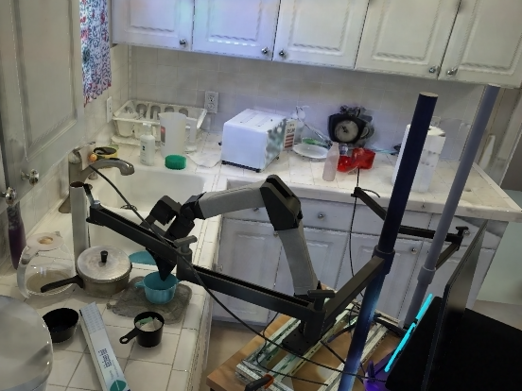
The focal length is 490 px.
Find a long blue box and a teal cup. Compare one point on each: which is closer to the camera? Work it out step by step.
Long blue box: pixel (105, 349), depth ≈ 117.3 cm
Teal cup: pixel (151, 280), depth ≈ 145.0 cm
Comparison: 117.3 < 145.0
Closer to the camera: long blue box
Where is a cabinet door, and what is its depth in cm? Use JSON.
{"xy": [36, 111], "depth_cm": 90.0}
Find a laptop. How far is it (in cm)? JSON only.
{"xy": [442, 367], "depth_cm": 104.1}
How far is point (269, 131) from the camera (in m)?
2.260
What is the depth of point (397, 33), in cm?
221.8
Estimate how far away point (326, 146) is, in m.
2.784
